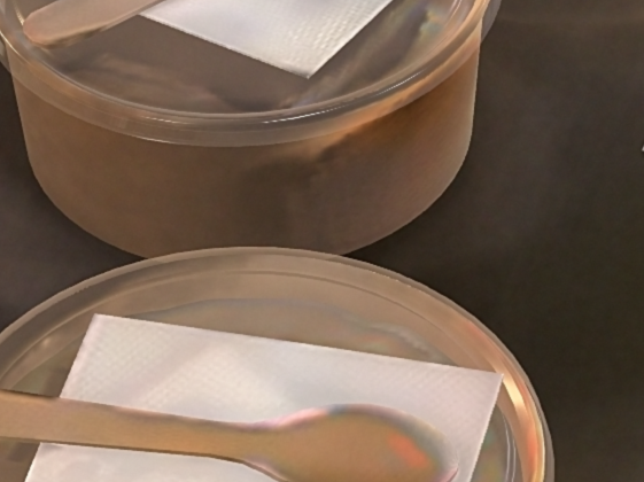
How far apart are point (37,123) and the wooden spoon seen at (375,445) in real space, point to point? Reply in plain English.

The segment joining point (37,123) and the wooden spoon seen at (375,445) has a length of 18.9 cm.

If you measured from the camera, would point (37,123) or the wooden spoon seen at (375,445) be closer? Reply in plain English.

Between point (37,123) and the wooden spoon seen at (375,445), the one more in the foreground is the wooden spoon seen at (375,445).

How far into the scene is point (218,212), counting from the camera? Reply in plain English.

Point (218,212) appears at a camera distance of 108.4 cm.

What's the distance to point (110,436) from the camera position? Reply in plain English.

Looking through the camera, point (110,436) is about 96.2 cm away.

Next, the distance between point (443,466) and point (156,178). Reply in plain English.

Straight-line distance, point (443,466) to point (156,178): 16.2 cm.

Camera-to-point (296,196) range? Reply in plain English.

Point (296,196) has a depth from the camera of 108.1 cm.

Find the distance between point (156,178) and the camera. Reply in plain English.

The z-distance from the camera to point (156,178) is 107.9 cm.

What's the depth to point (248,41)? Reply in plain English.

Point (248,41) is at a depth of 107.6 cm.

